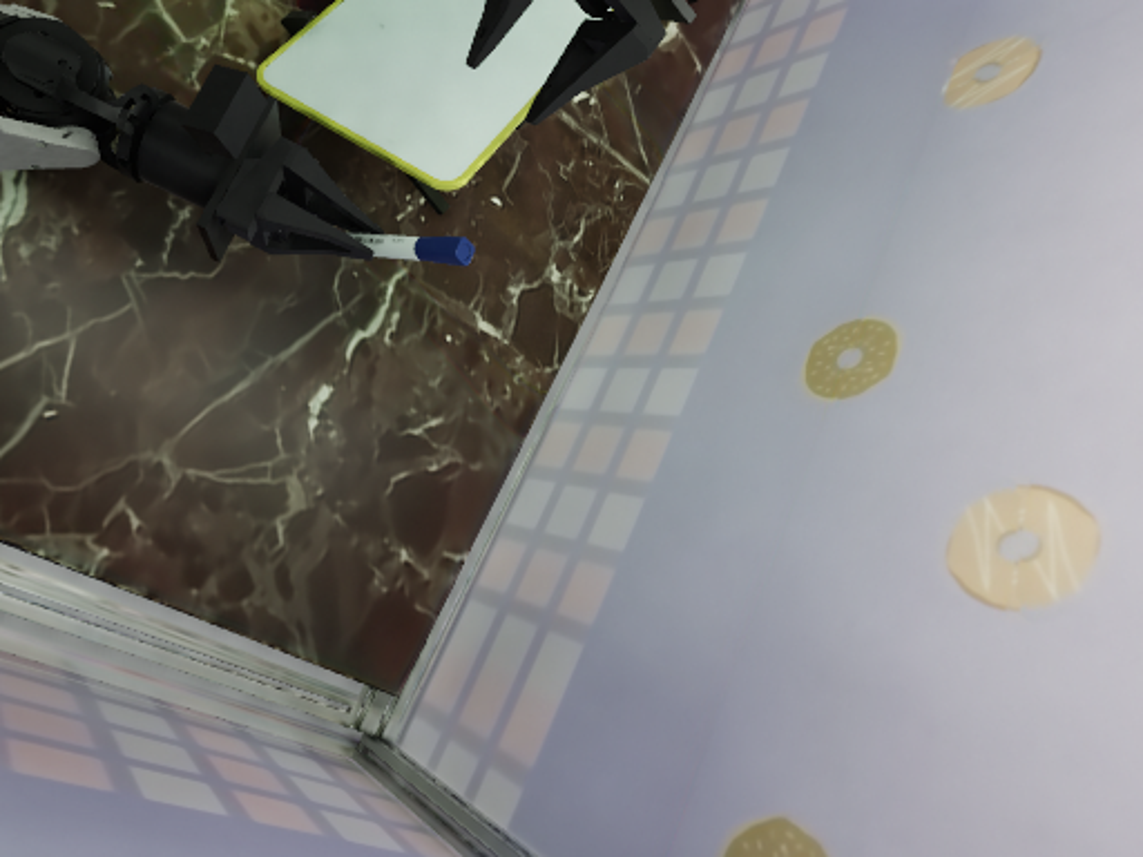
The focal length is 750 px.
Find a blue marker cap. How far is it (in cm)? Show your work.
Pixel: (449, 248)
Edge pixels: (415, 251), (475, 251)
Apparent span = 475 - 415 = 60 px
Real span ~ 4.2 cm
Depth = focal length * real span / apparent span = 750 * 4.2 / 60 = 52.5 cm
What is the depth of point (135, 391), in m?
0.620
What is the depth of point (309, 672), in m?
0.750
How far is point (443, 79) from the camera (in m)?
0.663
